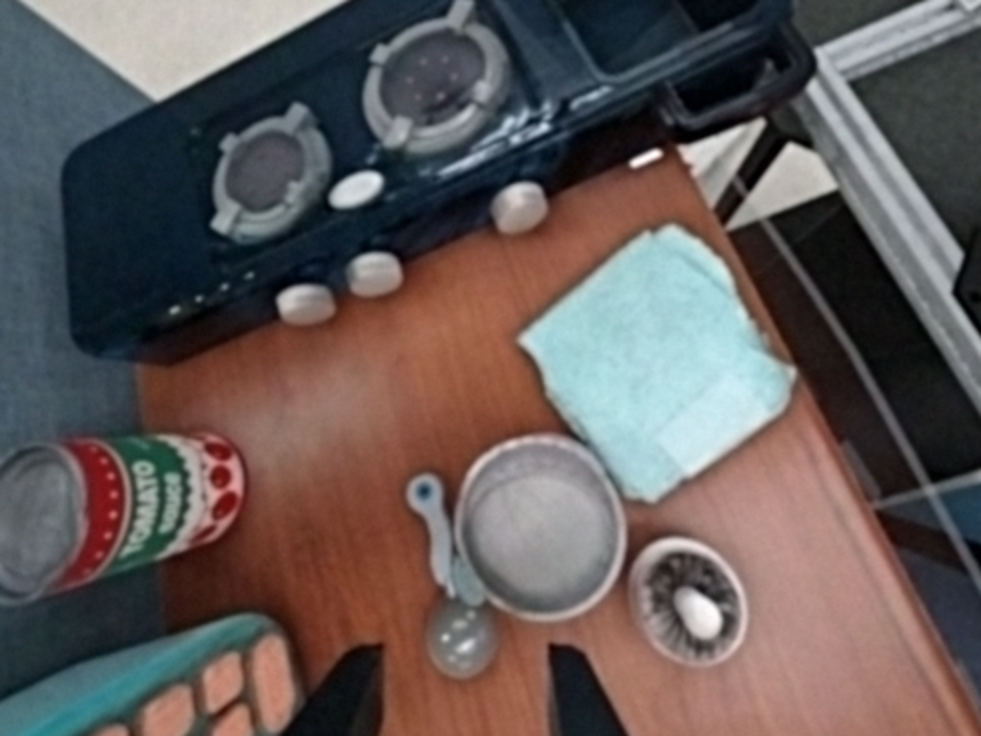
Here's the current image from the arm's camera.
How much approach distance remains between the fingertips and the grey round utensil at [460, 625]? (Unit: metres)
0.063 metres
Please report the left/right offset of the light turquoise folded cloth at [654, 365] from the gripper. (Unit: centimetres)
Right 8.7 centimetres
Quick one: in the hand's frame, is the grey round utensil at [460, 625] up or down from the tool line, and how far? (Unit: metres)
Down 0.028 metres
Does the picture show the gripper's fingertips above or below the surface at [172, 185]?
Below
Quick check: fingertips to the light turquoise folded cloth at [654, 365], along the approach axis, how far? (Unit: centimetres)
7.3 centimetres
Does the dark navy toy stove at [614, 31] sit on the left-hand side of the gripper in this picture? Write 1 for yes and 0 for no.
0
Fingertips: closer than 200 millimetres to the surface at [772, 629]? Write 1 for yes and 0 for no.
1
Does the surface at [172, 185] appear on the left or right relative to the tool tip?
Left
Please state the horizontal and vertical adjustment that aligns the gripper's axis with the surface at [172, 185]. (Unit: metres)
Left 0.185 metres, then up 0.199 metres
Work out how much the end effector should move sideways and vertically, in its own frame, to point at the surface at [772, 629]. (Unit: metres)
Right 0.132 metres, then down 0.023 metres
